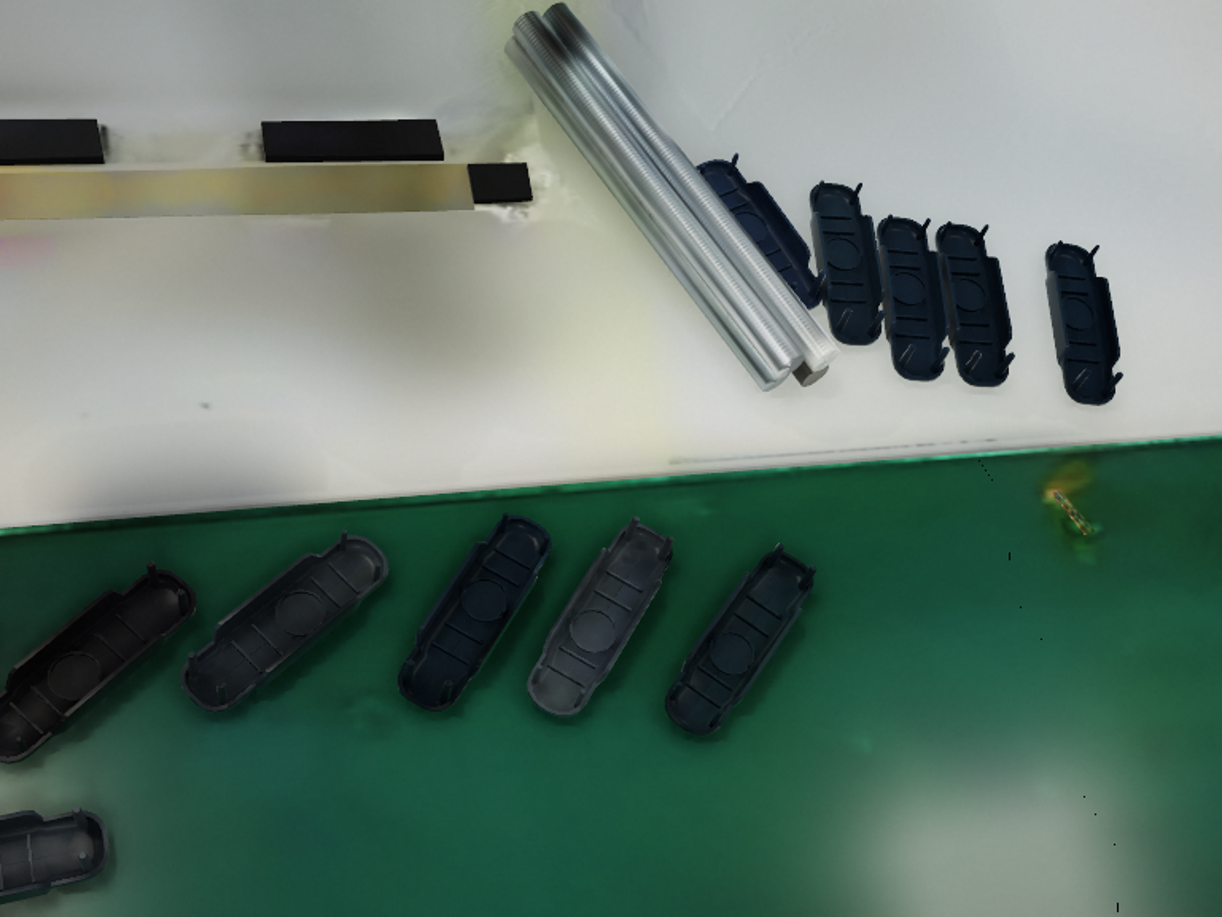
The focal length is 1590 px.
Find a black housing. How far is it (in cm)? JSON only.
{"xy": [115, 624], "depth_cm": 59.5}
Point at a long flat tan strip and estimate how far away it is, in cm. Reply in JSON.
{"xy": [489, 185], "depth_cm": 72.4}
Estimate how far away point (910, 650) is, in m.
0.665
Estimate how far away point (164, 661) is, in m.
0.595
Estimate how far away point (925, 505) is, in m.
0.701
